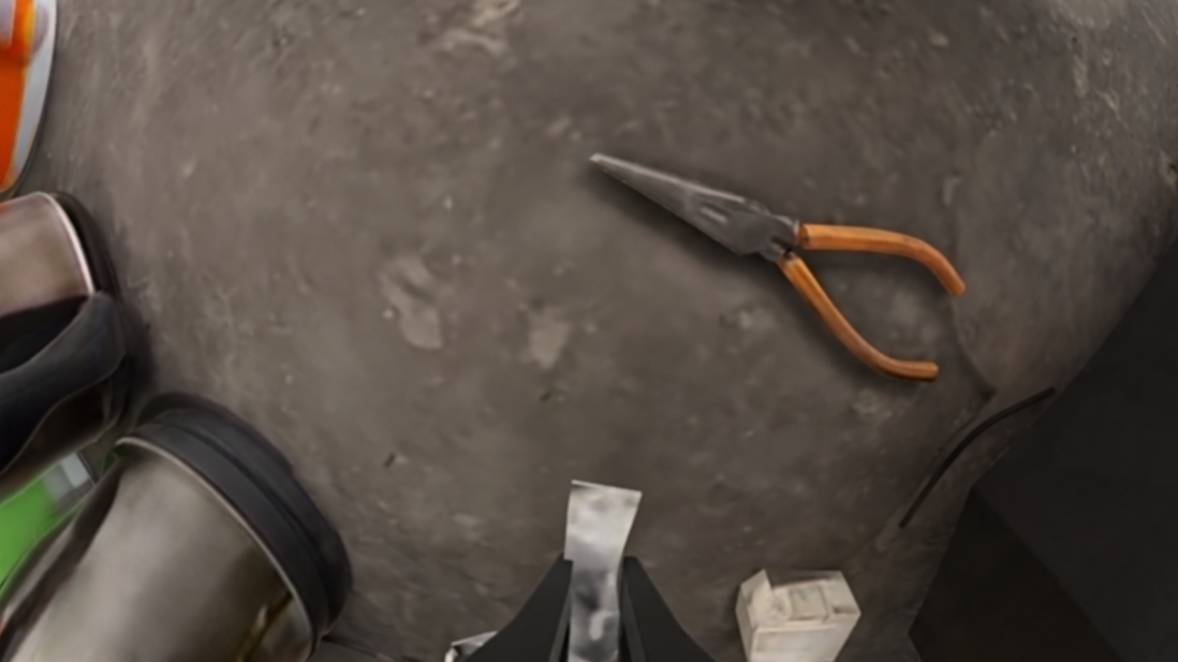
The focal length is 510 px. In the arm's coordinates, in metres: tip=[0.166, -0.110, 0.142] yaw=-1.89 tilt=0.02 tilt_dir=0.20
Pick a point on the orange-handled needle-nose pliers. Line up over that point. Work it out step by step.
Orange-handled needle-nose pliers: pixel (687, 195)
Going straight down, the gripper lands at: (607, 401)
Offset right in the picture ≈ 0.021 m
Offset up in the picture ≈ 0.080 m
Picture right, in the arm's axes = (cos(yaw), sin(yaw)) = (cos(-1.89), sin(-1.89)) = (-0.314, -0.949)
Picture up, in the arm's axes = (-sin(yaw), cos(yaw)) = (0.949, -0.314)
Move = offset right × picture right + offset up × picture up = 0.021 × (-0.314, -0.949) + 0.080 × (0.949, -0.314) = (0.069, -0.045) m
Target = tip + move = (0.166, -0.110) + (0.069, -0.045) = (0.235, -0.155) m
Length of the move = √(0.069² + (-0.045)²) = 0.082 m
Lined up before moving (within 0.02 m)? 0.082 ≥ 0.02, so no
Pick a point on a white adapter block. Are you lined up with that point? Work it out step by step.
White adapter block: pixel (804, 606)
Going straight down, the gripper lands at: (607, 401)
Offset right in the picture ≈ 0.097 m
Offset up in the picture ≈ -0.086 m
Picture right, in the arm's axes = (cos(yaw), sin(yaw)) = (cos(-1.89), sin(-1.89)) = (-0.314, -0.949)
Picture up, in the arm's axes = (-sin(yaw), cos(yaw)) = (0.949, -0.314)
Move = offset right × picture right + offset up × picture up = 0.097 × (-0.314, -0.949) + (-0.086) × (0.949, -0.314) = (-0.112, -0.065) m
Target = tip + move = (0.166, -0.110) + (-0.112, -0.065) = (0.054, -0.175) m
Length of the move = √((-0.112)² + (-0.065)²) = 0.129 m
Lined up (within 0.02 m)? 0.129 ≥ 0.02, so no
